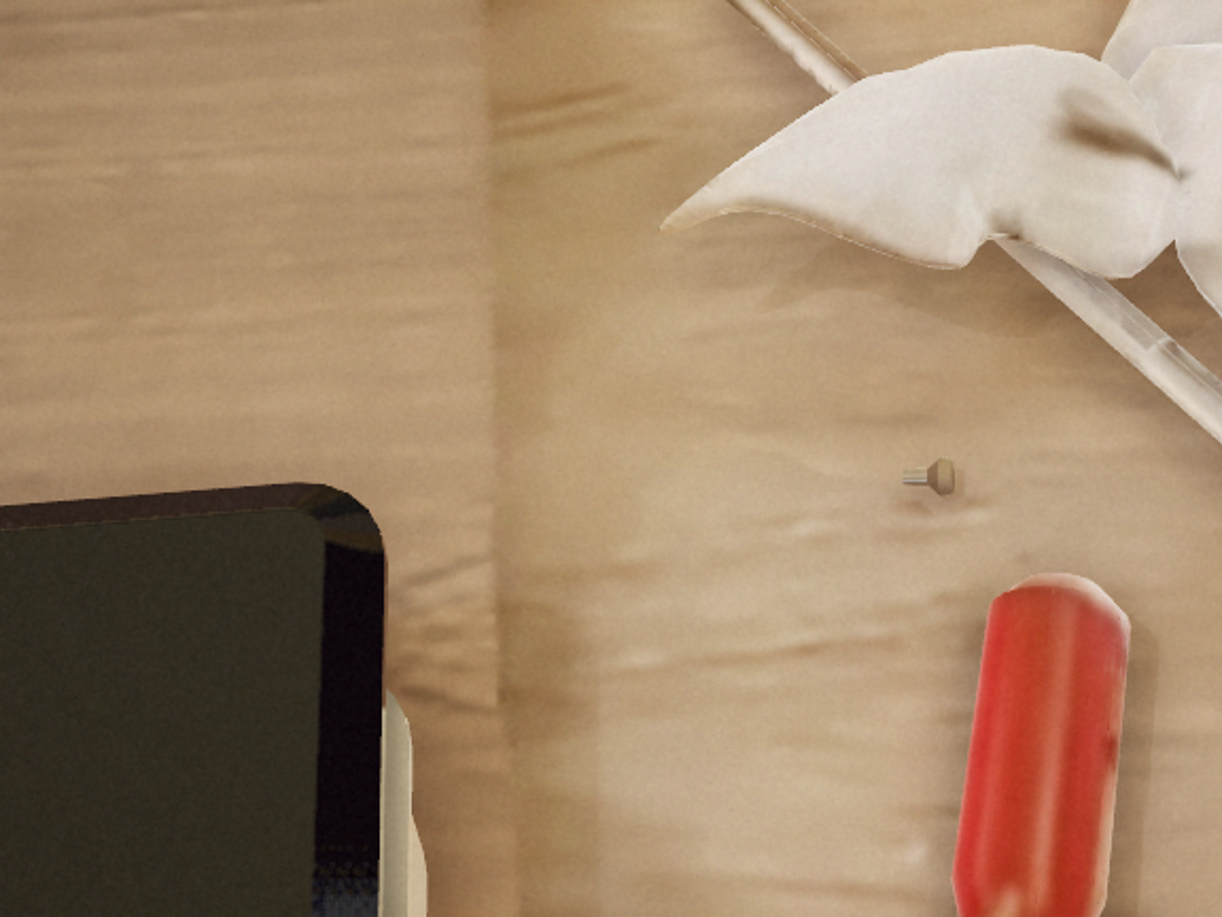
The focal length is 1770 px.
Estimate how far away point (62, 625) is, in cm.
16.6
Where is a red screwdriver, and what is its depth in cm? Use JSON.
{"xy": [1057, 782], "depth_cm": 17.6}
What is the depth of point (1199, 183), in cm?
20.5
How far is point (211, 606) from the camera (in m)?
0.166
